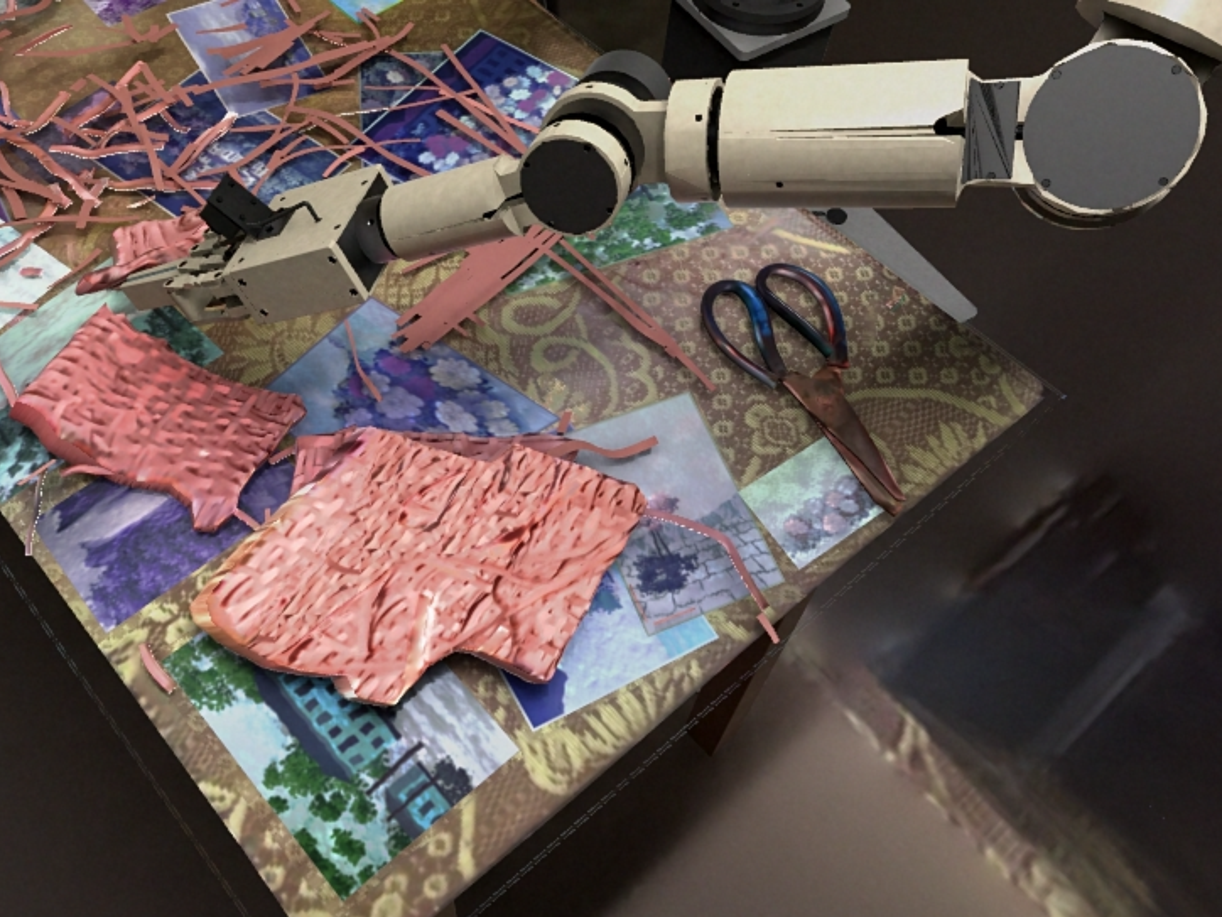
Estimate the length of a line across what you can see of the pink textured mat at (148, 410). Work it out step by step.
Real size: about 16.4 cm
Edges: (51, 359), (258, 468)
Size in the image = sqrt((258 - 51)^2 + (468 - 359)^2) = 234 px
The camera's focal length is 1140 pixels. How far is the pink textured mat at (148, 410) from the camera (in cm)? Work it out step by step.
Depth = focal length * real size / size in the image = 1140 * 16.4 / 234 = 79.9 cm
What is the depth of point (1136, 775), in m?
1.44
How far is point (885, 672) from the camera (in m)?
1.51
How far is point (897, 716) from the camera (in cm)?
148.1
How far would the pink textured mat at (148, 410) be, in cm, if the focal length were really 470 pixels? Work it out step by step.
Depth = focal length * real size / size in the image = 470 * 16.4 / 234 = 32.9 cm
